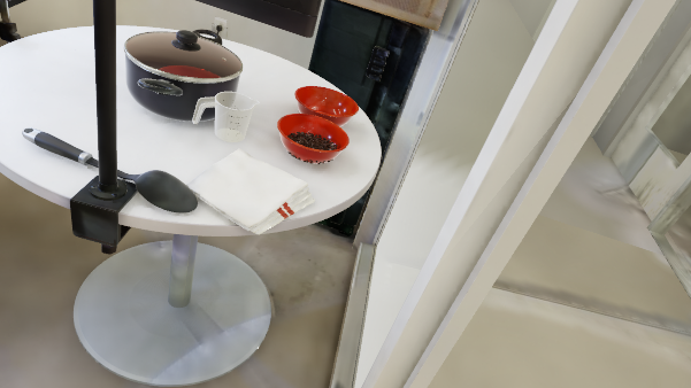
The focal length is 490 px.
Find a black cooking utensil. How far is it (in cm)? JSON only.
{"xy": [171, 187], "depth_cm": 82.7}
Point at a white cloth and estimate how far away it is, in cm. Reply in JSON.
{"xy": [276, 192], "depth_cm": 91.5}
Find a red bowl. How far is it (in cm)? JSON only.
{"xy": [337, 137], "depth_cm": 113.0}
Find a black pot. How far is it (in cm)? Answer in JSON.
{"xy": [184, 100], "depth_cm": 101.5}
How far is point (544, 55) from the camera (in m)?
0.506
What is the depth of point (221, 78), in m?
1.024
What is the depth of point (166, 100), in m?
1.011
